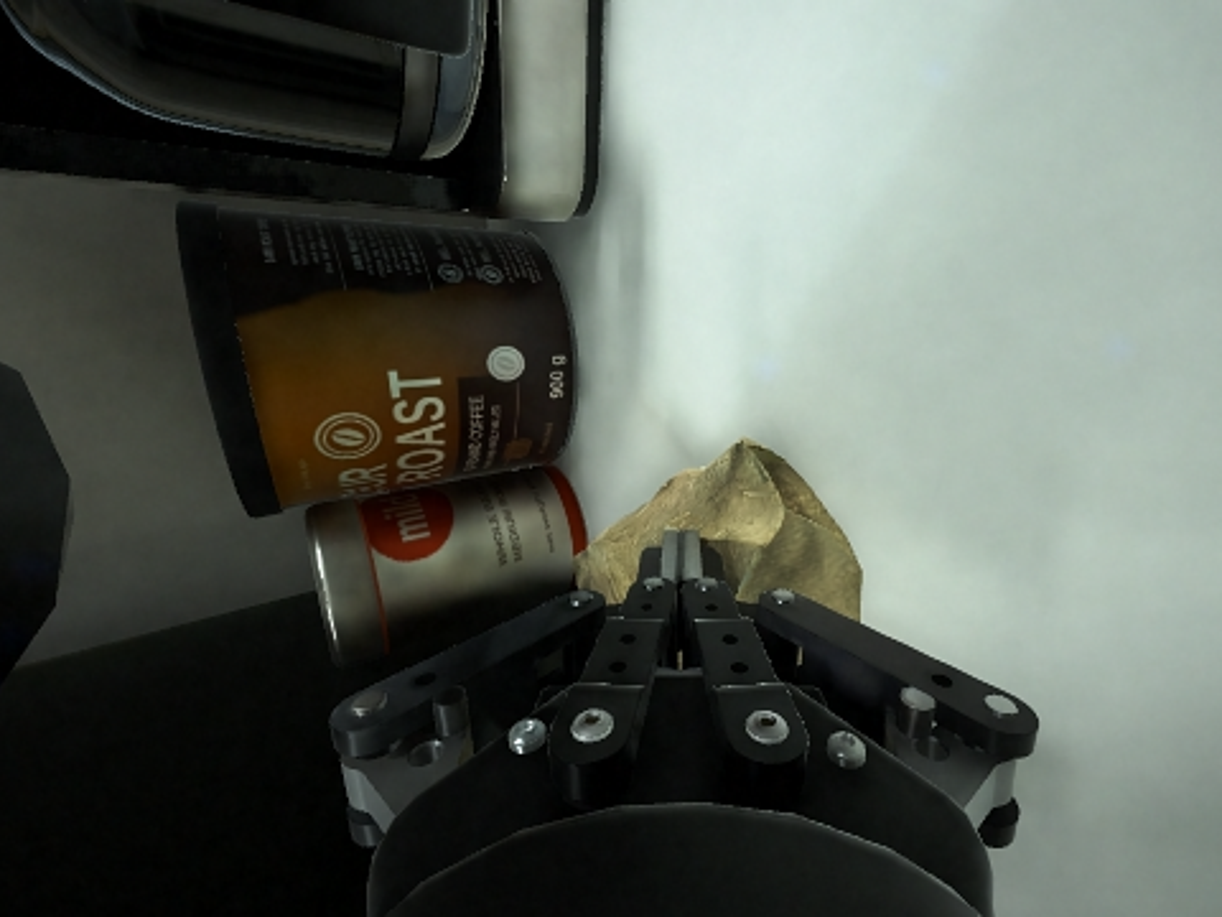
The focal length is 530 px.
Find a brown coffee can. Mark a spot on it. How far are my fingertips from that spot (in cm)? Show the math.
Where the fingertips would meet: pixel (680, 560), depth: about 18.1 cm
Brown coffee can: pixel (403, 327), depth: about 25.5 cm
Ahead = object depth - fingertip depth = 25.5 - 18.1 = 7.4 cm
Right of the fingertips: about -13.3 cm
Down from the fingertips: about -9.8 cm
Straight-line distance = sqrt(ahead^2 + right^2 + down^2) = sqrt(7.4^2 + (-13.3)^2 + (-9.8)^2) = 18.1 cm
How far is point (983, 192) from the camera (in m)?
0.124
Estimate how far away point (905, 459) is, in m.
0.151
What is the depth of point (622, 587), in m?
0.213
